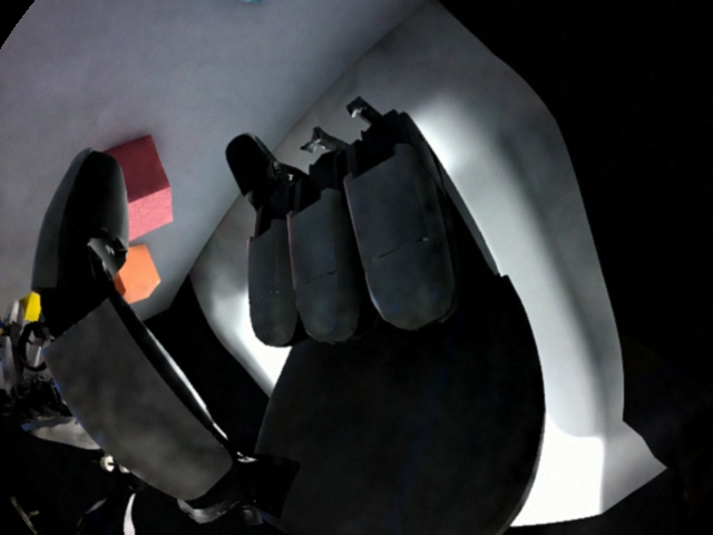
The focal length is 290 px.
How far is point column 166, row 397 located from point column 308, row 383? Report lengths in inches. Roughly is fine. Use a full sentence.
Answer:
Measured point to point, point column 166, row 397 and point column 308, row 383 are 2 in apart.
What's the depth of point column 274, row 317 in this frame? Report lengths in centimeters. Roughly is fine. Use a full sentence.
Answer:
The z-distance from the camera to point column 274, row 317 is 6 cm.
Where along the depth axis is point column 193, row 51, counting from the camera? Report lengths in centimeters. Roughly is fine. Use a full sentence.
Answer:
Along the camera's viewing axis, point column 193, row 51 is 14 cm out.
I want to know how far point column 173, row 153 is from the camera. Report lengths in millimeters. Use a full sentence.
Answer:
Along the camera's viewing axis, point column 173, row 153 is 222 mm out.
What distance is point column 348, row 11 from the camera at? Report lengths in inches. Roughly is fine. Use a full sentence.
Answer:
The distance between the lens and point column 348, row 11 is 7 in.
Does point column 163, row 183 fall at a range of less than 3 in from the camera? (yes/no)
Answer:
No.
